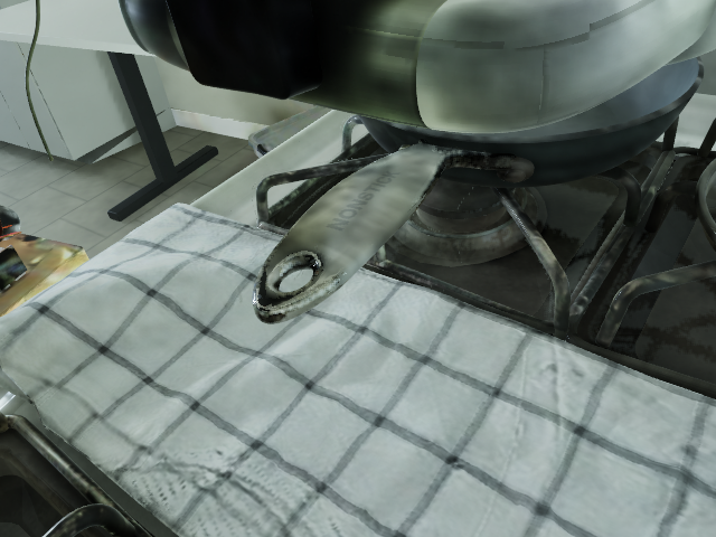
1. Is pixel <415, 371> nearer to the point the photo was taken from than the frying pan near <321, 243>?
No
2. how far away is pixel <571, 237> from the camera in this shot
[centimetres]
38.1
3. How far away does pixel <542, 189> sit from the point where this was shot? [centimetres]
42.8
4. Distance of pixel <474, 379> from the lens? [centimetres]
25.9
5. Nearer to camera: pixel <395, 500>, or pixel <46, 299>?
pixel <395, 500>
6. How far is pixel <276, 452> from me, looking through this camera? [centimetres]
24.3
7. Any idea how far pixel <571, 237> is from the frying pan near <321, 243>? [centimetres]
26.4
